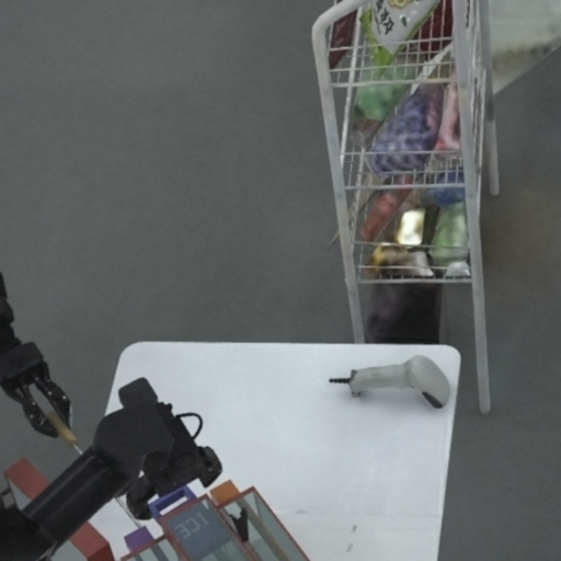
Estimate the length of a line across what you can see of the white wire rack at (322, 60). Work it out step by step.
Actual span ≈ 27.8 cm
Edges: (336, 211), (479, 203)
Span in pixels = √((479 - 336)² + (211 - 203)²) = 143 px
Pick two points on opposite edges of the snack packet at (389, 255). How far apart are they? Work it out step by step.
Actual span ≈ 7.0 cm
Edges: (371, 255), (406, 255)
Span in pixels = 406 - 371 = 35 px
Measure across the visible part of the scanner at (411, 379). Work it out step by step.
Actual span ≈ 16.9 cm
Edges: (350, 371), (450, 384)
Span in pixels = √((450 - 350)² + (384 - 371)²) = 101 px
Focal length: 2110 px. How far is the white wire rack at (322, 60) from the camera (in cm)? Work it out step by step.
Distance = focal length · actual span / span in pixels = 2110 · 27.8 / 143 = 410.2 cm
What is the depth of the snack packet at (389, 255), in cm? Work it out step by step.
Distance = focal length · actual span / span in pixels = 2110 · 7.0 / 35 = 422.0 cm
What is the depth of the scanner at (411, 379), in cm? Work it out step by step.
Distance = focal length · actual span / span in pixels = 2110 · 16.9 / 101 = 353.1 cm
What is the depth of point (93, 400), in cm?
467.4
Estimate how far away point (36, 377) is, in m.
3.512
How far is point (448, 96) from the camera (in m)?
4.143
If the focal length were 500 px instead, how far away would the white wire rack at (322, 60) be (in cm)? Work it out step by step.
Distance = focal length · actual span / span in pixels = 500 · 27.8 / 143 = 97.2 cm
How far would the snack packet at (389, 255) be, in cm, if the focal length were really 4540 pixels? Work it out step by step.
Distance = focal length · actual span / span in pixels = 4540 · 7.0 / 35 = 908.0 cm
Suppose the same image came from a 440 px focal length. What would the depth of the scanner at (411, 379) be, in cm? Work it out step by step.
Distance = focal length · actual span / span in pixels = 440 · 16.9 / 101 = 73.6 cm
